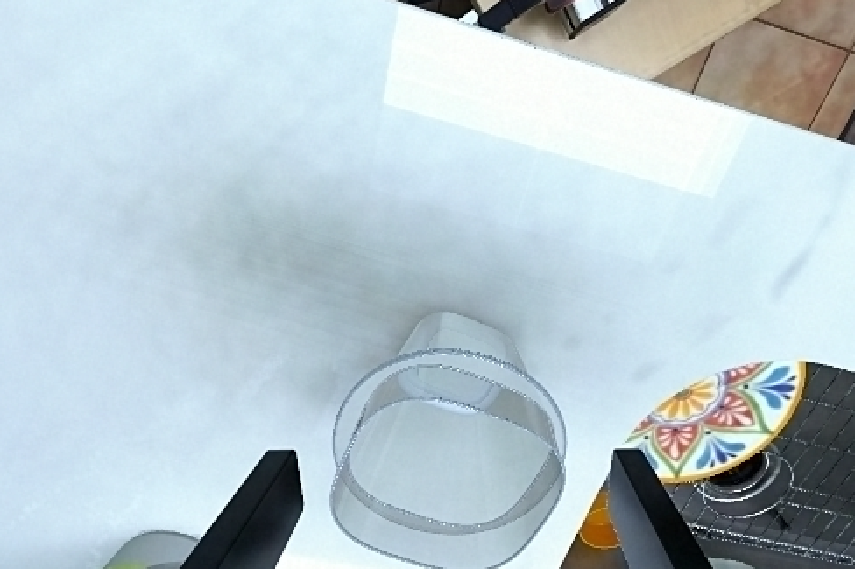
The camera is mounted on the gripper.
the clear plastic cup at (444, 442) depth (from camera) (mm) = 153
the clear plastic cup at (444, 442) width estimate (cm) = 7.4
